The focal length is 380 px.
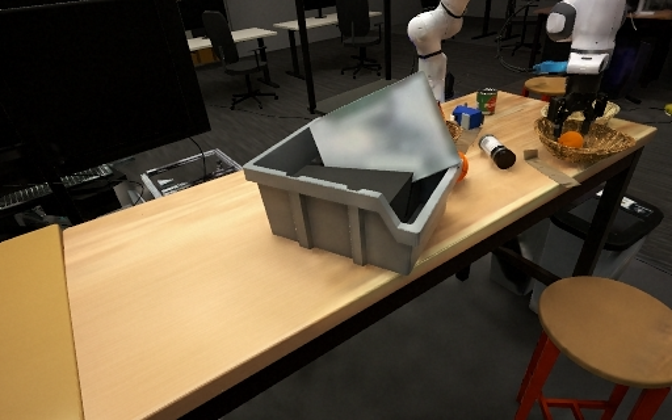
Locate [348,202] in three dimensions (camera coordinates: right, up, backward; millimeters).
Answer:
(21, 12, -622)

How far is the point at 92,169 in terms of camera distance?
1.72 metres

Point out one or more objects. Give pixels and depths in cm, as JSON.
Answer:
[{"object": "can", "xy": [486, 97], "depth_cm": 124.6}, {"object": "blue toy", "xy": [470, 116], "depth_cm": 116.1}, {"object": "grey plastic storage bin", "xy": [356, 225], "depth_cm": 64.6}, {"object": "stool", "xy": [570, 310], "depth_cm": 98.1}, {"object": "brown basket", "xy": [549, 142], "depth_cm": 95.5}, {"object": "jar", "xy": [491, 147], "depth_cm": 99.1}]

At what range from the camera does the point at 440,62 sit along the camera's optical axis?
4.900 ft

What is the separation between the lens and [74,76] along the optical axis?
4.626 feet

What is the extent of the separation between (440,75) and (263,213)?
3.387 feet

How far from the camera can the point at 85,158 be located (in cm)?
156.3

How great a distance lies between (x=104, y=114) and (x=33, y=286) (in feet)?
3.35

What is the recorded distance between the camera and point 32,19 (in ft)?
4.19

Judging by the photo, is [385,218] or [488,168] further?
[488,168]

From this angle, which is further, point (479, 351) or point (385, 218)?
point (479, 351)

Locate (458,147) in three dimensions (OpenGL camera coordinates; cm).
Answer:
(35.4, 18.0, -109.0)

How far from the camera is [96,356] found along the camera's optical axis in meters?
0.58

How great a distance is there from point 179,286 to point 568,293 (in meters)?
0.98

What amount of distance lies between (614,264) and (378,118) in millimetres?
1264

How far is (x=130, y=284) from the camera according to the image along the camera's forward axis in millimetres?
713

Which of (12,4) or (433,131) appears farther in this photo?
(12,4)

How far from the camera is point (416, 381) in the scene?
157.5 centimetres
